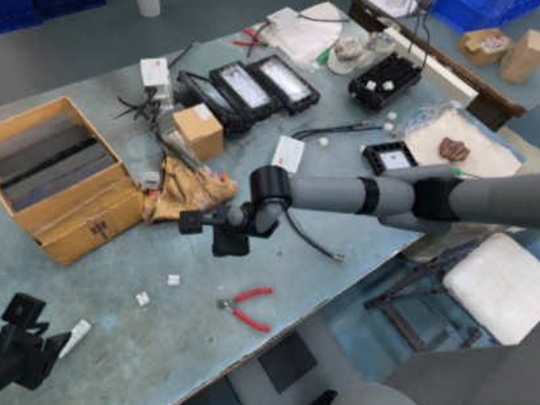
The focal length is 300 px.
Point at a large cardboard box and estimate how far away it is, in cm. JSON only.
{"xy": [103, 207], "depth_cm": 63.5}
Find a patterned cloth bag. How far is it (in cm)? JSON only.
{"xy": [211, 195], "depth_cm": 76.0}
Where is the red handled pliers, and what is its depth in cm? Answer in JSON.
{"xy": [236, 311], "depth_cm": 66.1}
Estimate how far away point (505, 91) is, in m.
1.116
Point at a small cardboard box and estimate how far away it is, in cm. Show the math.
Location: (208, 141)
Edge pixels: (185, 109), (218, 154)
Span in the image = √((218 - 185)² + (154 - 109)²) = 56 px
Physical span ≈ 15.4 cm
Depth = focal length × physical span / span in the image = 300 × 15.4 / 56 = 82.5 cm
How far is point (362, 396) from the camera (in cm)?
22.1
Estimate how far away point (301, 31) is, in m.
1.203
